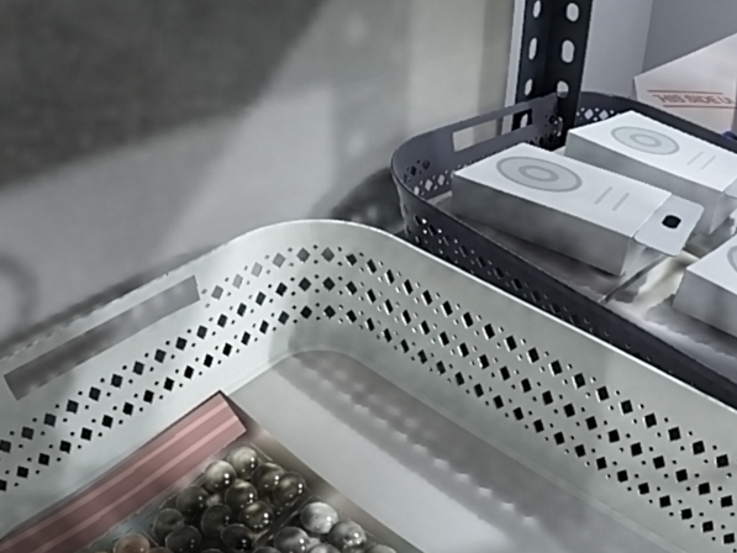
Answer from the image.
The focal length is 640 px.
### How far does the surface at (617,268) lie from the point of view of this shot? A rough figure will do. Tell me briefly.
Roughly 32 centimeters from the viewpoint.

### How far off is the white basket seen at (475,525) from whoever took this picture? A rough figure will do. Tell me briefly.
Around 26 centimeters.

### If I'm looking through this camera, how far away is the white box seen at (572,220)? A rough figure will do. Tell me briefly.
The depth is 33 centimeters.

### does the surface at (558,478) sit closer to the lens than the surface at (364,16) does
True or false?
True

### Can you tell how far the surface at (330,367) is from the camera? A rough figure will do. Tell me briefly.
Close to 33 centimeters.

